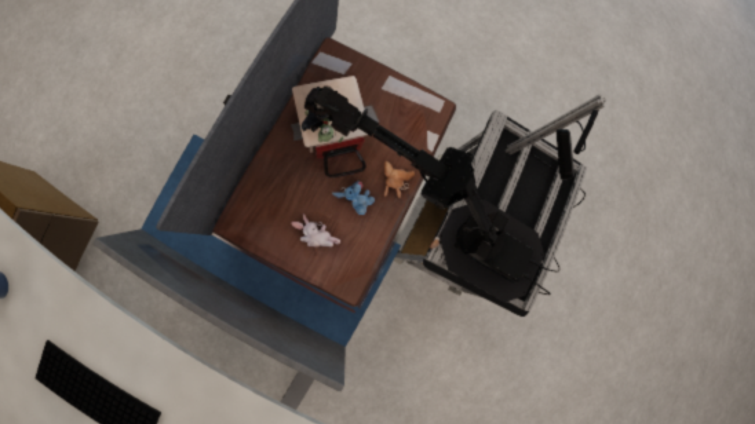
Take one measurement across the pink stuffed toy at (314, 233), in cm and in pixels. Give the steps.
True size ≈ 10.7 cm
Edges: (296, 221), (333, 246)
Size in pixels = √((333 - 296)² + (246 - 221)²) = 45 px
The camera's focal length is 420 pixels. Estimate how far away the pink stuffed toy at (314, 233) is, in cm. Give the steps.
Depth = focal length × true size / size in pixels = 420 × 10.7 / 45 = 99.9 cm
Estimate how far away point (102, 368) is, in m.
0.88
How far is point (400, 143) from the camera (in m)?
0.74
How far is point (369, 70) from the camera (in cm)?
108.7
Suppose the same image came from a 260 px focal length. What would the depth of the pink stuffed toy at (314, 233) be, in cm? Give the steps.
Depth = focal length × true size / size in pixels = 260 × 10.7 / 45 = 61.8 cm
